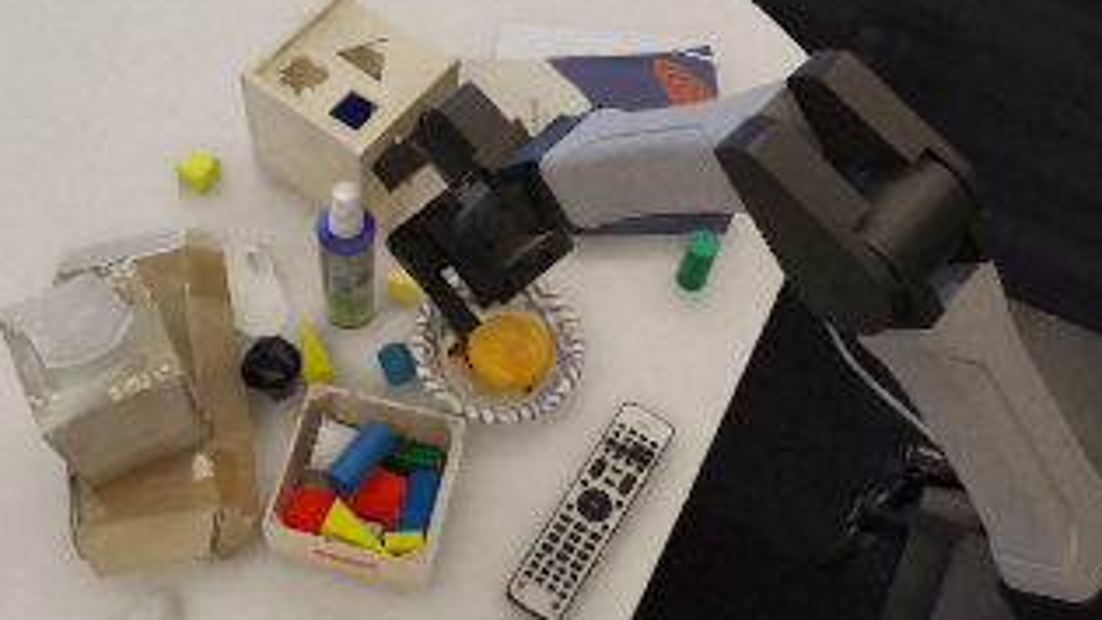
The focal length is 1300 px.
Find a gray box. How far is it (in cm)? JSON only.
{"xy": [152, 418], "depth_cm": 99.5}
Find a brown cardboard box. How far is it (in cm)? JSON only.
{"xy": [127, 537], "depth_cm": 103.3}
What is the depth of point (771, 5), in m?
2.348
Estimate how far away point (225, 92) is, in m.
1.316
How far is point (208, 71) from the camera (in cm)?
133.0
